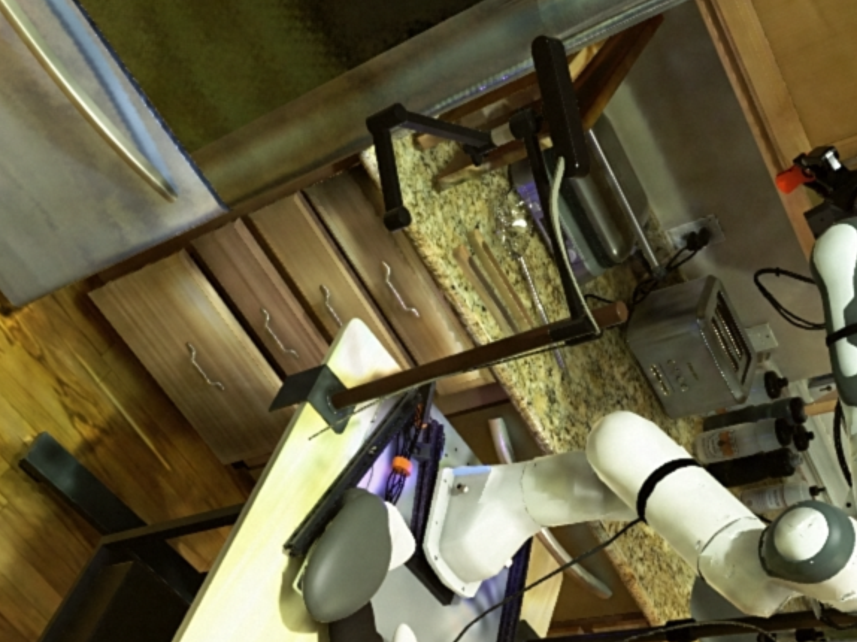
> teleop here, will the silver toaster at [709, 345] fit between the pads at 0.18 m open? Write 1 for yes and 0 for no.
0
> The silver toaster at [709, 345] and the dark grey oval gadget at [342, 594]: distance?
1.18 m
